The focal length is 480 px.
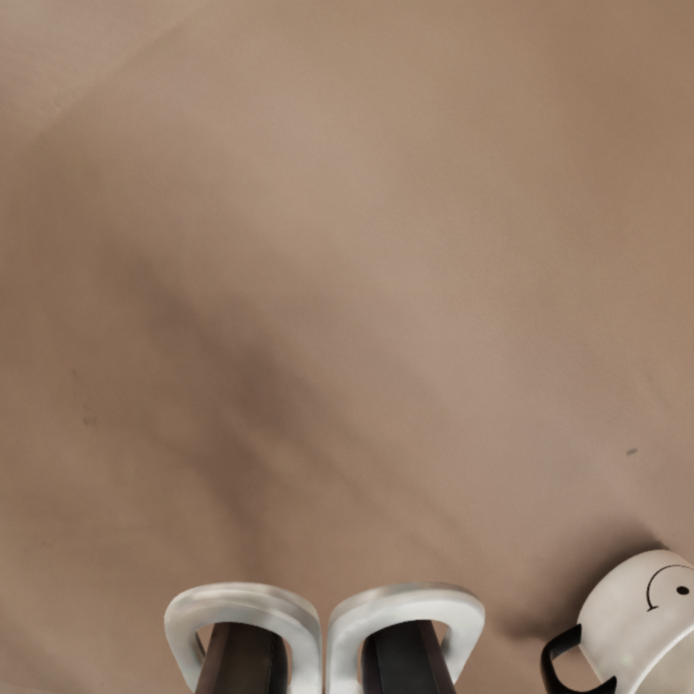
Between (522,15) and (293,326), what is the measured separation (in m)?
0.23

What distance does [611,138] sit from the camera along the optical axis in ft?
0.76

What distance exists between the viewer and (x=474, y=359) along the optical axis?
0.24 meters

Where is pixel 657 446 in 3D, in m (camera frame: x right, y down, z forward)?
(0.188, 0.063, 0.244)

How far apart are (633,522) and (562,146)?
0.23 meters

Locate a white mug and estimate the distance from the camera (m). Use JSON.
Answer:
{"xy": [648, 654], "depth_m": 0.169}

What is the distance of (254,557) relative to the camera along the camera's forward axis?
0.25 m

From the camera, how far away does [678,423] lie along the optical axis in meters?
0.24

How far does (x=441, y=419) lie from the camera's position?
246 millimetres

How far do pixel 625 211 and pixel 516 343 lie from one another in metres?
0.10

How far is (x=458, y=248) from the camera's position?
0.24 metres

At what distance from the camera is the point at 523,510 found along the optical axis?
24.8 cm

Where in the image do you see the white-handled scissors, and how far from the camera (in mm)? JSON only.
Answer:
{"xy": [463, 632], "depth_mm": 98}

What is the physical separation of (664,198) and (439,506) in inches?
8.78

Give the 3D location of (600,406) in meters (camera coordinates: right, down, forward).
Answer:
(0.143, 0.036, 0.243)

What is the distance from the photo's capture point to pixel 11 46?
236mm
